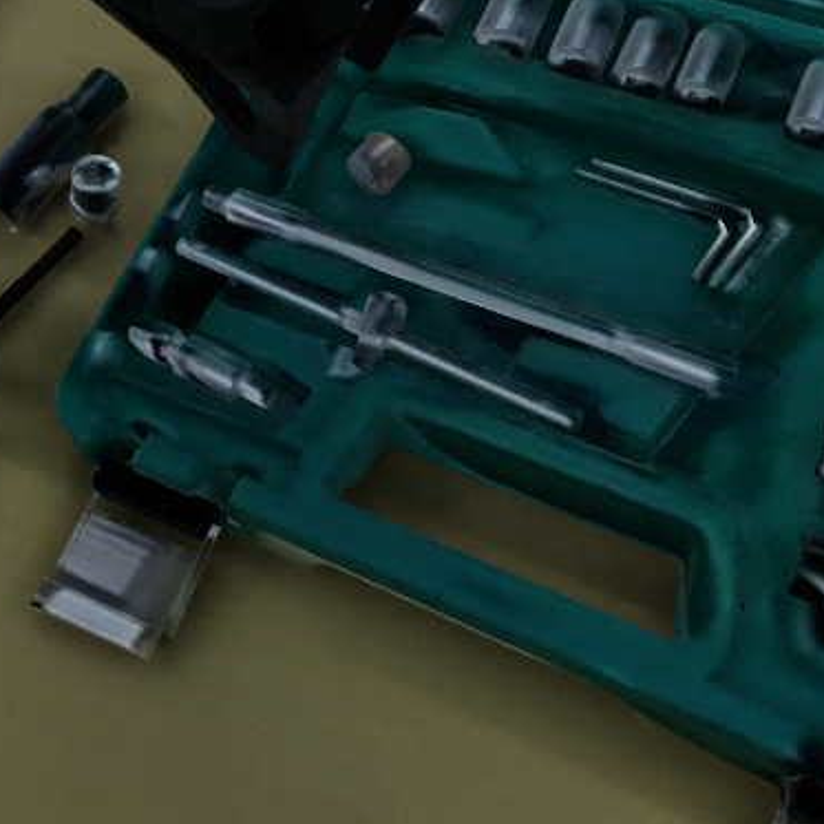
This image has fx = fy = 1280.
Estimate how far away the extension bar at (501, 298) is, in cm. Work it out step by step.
True size ≈ 14.0 cm
Edge pixels: (203, 194), (732, 379)
Apparent size = sqrt((732 - 203)^2 + (379 - 194)^2) = 560 px
Depth = focal length * true size / apparent size = 1280 * 14.0 / 560 = 32.0 cm
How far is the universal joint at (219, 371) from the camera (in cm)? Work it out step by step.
True size ≈ 4.1 cm
Edge pixels: (130, 327), (273, 399)
Apparent size = sqrt((273 - 130)^2 + (399 - 327)^2) = 160 px
Depth = focal length * true size / apparent size = 1280 * 4.1 / 160 = 32.8 cm
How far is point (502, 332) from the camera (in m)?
0.327
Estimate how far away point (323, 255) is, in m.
0.333
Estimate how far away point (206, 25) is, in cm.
22.3
